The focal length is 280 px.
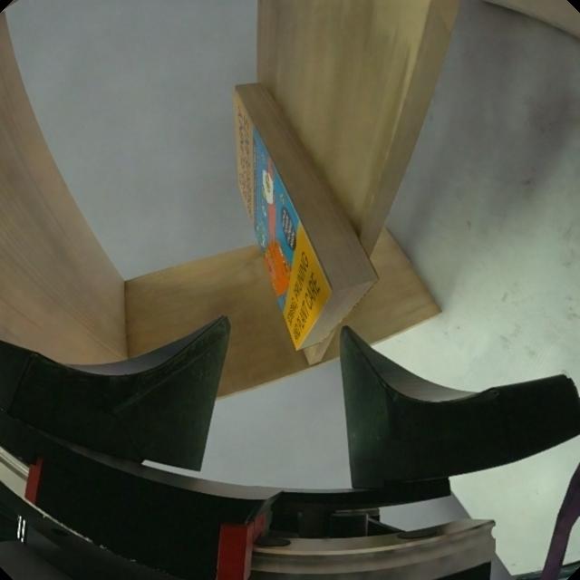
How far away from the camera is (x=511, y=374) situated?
24.4cm

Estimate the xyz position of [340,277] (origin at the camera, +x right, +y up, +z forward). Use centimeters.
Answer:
(2.2, 0.5, 12.0)

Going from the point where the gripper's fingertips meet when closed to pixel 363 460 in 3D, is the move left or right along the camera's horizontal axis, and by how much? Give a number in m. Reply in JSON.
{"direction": "right", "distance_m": 0.030}

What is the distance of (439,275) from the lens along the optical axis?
34.1cm

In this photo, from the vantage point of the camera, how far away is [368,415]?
0.08 metres

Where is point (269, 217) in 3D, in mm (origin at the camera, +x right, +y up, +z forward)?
(-15, 52, 192)

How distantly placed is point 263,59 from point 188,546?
0.867 ft

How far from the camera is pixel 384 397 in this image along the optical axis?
6.8 centimetres

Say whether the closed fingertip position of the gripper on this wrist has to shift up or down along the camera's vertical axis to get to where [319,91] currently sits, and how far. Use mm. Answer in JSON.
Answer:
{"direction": "up", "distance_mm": 117}

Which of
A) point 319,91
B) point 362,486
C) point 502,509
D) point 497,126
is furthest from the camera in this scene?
point 502,509

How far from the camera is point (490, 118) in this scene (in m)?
0.19

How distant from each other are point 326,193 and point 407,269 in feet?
0.96

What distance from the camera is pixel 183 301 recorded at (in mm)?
338

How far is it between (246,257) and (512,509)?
1.858 ft

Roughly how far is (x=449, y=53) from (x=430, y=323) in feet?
1.22

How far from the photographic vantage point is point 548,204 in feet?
0.53

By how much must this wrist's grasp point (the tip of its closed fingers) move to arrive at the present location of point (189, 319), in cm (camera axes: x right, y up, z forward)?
(-11.9, -2.2, 18.7)

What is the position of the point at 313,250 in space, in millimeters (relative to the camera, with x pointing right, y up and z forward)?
(10, 18, 124)

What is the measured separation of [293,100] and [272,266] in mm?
135

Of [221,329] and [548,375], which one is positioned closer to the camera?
[221,329]

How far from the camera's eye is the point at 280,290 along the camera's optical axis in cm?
22.9

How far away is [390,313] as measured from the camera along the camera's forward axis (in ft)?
1.13

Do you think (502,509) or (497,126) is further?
(502,509)

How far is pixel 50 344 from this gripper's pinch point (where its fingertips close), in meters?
0.17

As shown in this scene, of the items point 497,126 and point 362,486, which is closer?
point 362,486

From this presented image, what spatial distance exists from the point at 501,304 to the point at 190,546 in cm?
33.9

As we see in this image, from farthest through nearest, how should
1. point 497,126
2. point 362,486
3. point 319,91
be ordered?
point 497,126
point 319,91
point 362,486
